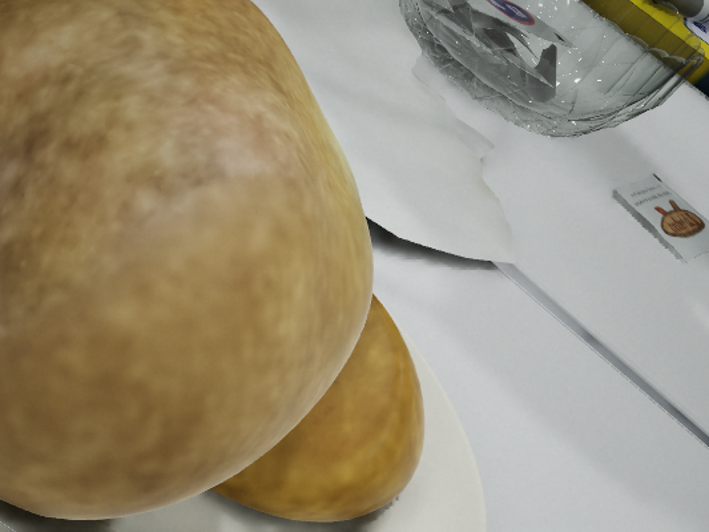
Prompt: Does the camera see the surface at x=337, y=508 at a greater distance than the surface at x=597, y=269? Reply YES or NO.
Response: NO

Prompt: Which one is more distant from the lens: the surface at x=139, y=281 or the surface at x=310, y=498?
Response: the surface at x=310, y=498

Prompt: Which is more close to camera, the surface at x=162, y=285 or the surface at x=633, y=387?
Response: the surface at x=162, y=285

